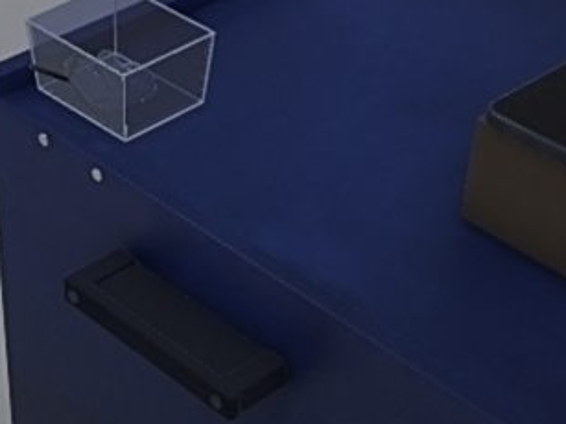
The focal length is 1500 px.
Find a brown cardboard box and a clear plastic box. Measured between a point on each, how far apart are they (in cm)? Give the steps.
Brown cardboard box: at (544, 203), depth ≈ 75.5 cm
Clear plastic box: at (157, 30), depth ≈ 89.3 cm
Offset across the image ≈ 22.6 cm
Depth offset = 89.3 - 75.5 = 13.8 cm
Straight-line distance = √(offset across the image² + depth offset²) = √(22.6² + 13.8²) = 26.5 cm
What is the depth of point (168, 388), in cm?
89.8
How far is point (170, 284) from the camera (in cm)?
84.2
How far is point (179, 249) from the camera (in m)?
0.82
